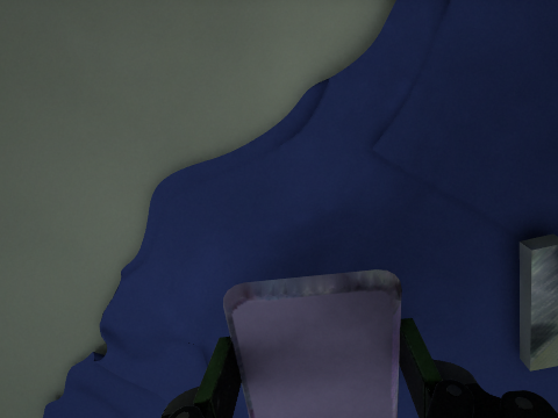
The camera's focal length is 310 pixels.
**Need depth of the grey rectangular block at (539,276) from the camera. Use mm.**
184 mm

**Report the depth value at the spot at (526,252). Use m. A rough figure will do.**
0.18 m

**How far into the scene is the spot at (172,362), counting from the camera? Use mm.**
249 mm

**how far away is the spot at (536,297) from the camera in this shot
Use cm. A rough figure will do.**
19 cm

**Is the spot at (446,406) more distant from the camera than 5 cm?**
yes

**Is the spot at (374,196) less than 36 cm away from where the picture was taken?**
yes

